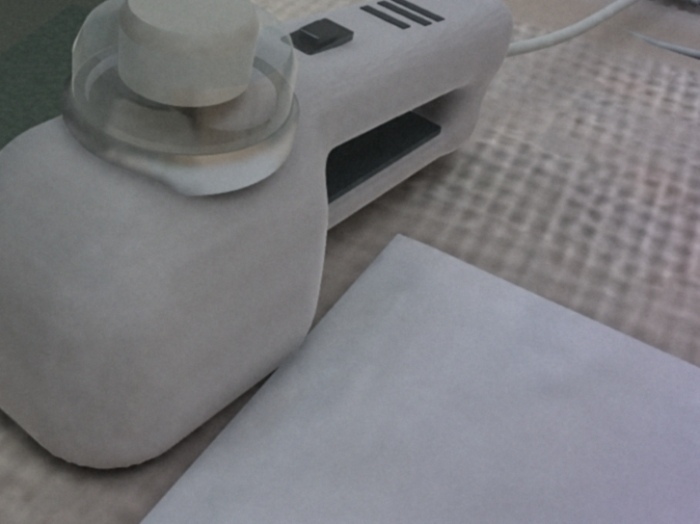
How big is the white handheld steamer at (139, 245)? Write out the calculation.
True span ≈ 14.8 cm
Edge pixels: (4, 412), (333, 9)
Apparent span = √((333 - 4)² + (412 - 9)²) = 520 px
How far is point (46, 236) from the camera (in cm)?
25.0
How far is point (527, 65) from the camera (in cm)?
48.3
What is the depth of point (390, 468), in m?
0.279
